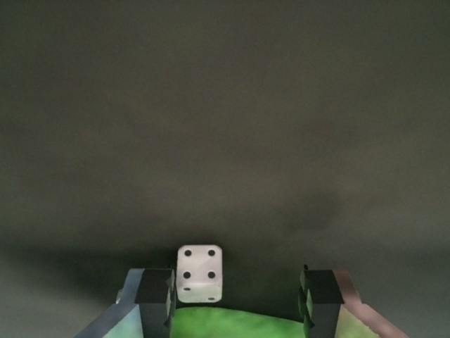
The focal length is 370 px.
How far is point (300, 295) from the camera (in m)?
0.126
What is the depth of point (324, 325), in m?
0.112
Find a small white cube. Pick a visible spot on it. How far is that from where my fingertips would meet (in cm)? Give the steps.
Where the fingertips would meet: pixel (236, 283), depth ≈ 12.8 cm
Small white cube: pixel (207, 286), depth ≈ 12.5 cm
Forward = object depth − fingertip depth = 12.5 − 12.8 = -0.3 cm
Right of the fingertips ≈ -1.0 cm
Down from the fingertips ≈ 0.0 cm
Total distance = √(forward² + right² + down²) = √((-0.3)² + (-1.0)² + 0.0²) = 1.0 cm
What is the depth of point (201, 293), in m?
0.129
